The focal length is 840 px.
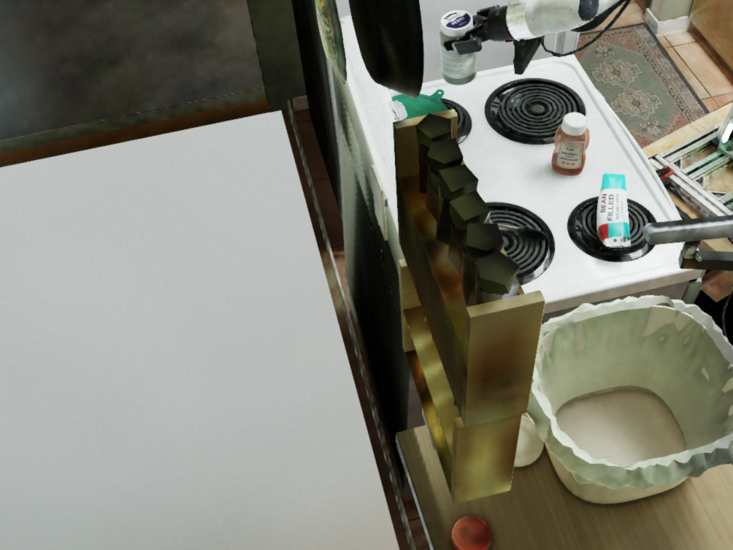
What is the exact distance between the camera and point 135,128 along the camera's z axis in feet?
11.45

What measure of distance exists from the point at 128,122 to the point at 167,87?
0.23 m

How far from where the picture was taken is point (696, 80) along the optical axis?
3448 millimetres

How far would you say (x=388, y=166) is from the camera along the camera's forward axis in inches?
65.17

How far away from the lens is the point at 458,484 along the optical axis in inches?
47.58

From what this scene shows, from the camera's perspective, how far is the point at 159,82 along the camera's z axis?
3369mm

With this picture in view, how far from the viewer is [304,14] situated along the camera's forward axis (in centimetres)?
263.6

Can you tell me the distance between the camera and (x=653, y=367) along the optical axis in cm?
151.2

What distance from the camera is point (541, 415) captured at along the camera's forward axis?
1314 millimetres

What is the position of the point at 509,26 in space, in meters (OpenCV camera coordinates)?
(0.306, -0.529, 1.797)

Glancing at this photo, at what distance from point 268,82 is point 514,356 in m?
2.66

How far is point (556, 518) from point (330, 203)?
6.232ft

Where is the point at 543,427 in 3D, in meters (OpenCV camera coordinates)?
(0.274, 0.237, 1.306)

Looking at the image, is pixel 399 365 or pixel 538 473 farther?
pixel 399 365

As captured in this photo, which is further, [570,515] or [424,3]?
[424,3]

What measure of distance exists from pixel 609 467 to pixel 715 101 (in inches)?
100.19

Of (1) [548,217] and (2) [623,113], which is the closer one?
(1) [548,217]
